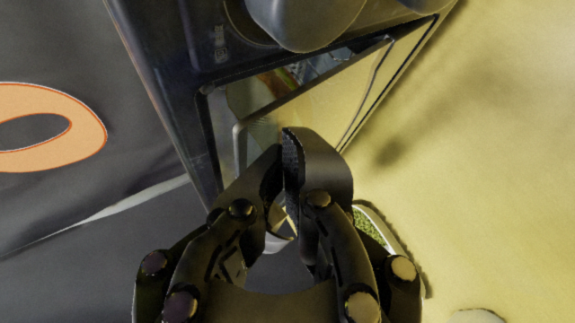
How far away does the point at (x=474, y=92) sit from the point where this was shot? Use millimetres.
176mm
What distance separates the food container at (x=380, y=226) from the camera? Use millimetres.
319mm
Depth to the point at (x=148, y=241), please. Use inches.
34.9in
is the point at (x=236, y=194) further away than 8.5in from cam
no
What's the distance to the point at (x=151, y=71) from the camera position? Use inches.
3.0in
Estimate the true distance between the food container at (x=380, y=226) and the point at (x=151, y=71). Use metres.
0.315m
